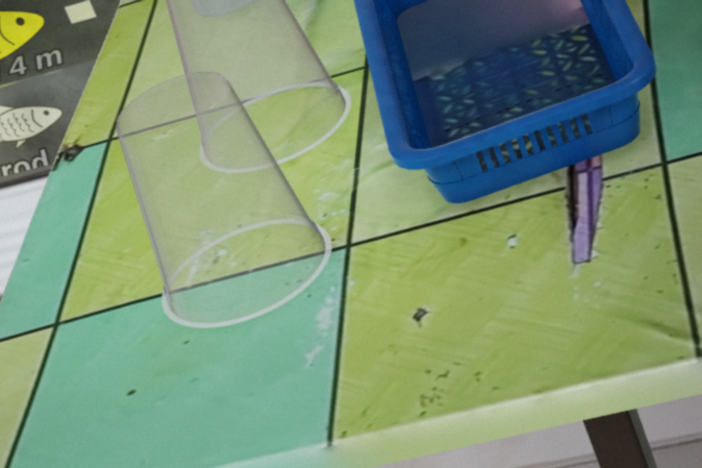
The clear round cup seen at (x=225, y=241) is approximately 0.09 m in width.
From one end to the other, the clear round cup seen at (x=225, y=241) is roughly 0.15 m.
